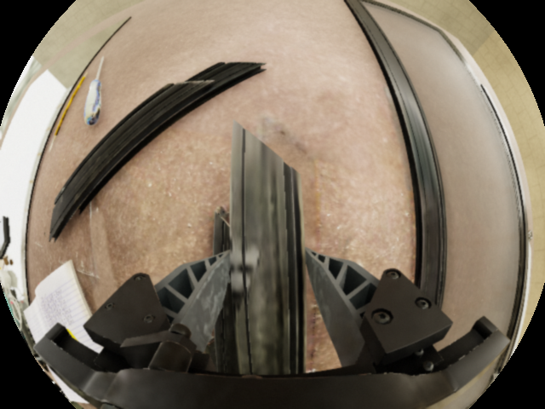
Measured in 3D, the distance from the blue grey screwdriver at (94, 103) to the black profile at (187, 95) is 0.184 metres.
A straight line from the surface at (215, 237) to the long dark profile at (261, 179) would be 0.070 metres long.
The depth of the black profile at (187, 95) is 0.173 metres.
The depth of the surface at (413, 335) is 0.029 metres.
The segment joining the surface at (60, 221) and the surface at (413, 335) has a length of 0.328 metres.
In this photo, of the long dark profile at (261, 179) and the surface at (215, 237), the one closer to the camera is the long dark profile at (261, 179).
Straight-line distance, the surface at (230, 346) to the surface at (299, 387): 0.169 metres.
